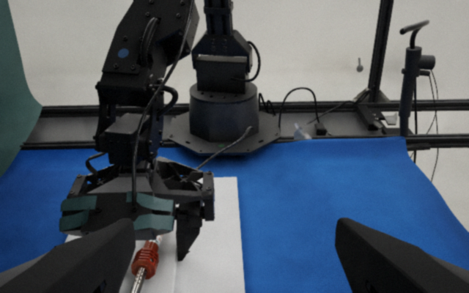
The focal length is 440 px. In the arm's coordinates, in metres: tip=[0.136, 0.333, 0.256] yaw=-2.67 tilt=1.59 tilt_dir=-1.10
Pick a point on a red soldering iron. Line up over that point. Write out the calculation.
Red soldering iron: at (142, 260)
Where the gripper would land: below the image
Offset right in the image ≈ -0.098 m
Offset up in the image ≈ 0.237 m
Image right, in the arm's axes = (cos(yaw), sin(yaw)) = (cos(-2.67), sin(-2.67)) = (-0.891, -0.454)
Image up, in the arm's axes = (-sin(yaw), cos(yaw)) = (0.454, -0.891)
Move = offset right × image right + offset up × image up = -0.098 × (-0.891, -0.454) + 0.237 × (0.454, -0.891) = (0.195, -0.167) m
Goal = tip + move = (0.136, 0.333) + (0.195, -0.167) = (0.331, 0.166) m
Length of the move = √(0.195² + (-0.167)²) = 0.257 m
Lined up to begin with (within 0.02 m)? 0.257 ≥ 0.02, so no
